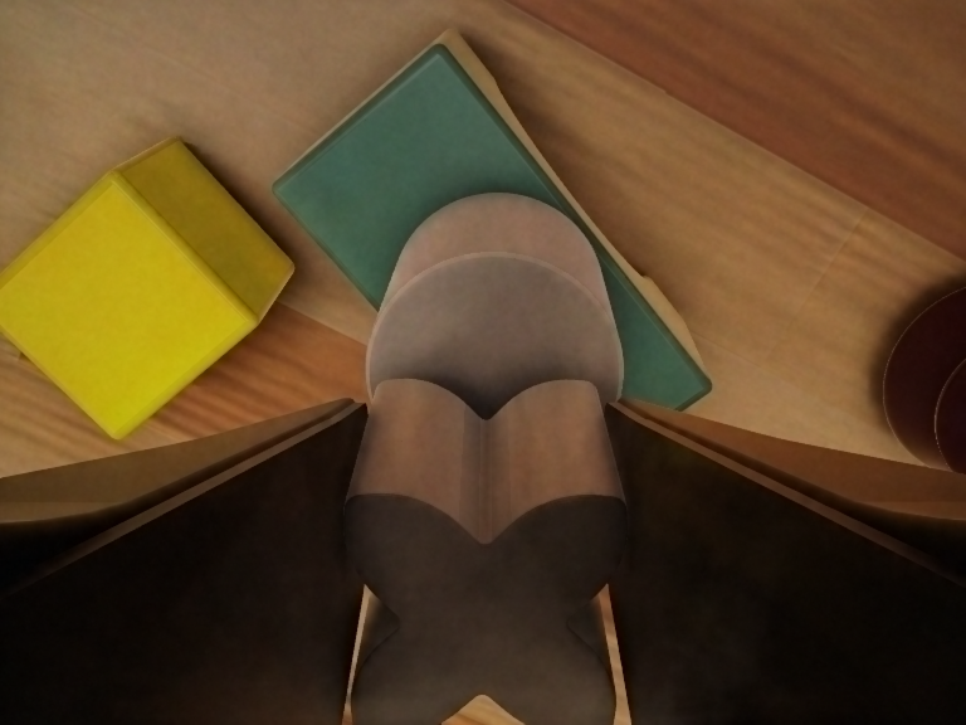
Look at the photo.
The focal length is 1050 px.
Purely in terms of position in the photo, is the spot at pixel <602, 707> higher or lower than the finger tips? lower
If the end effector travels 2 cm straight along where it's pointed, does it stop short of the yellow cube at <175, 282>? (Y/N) Y
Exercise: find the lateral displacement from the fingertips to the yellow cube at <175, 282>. 4.2 cm left
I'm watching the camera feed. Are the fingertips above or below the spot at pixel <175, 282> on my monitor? below
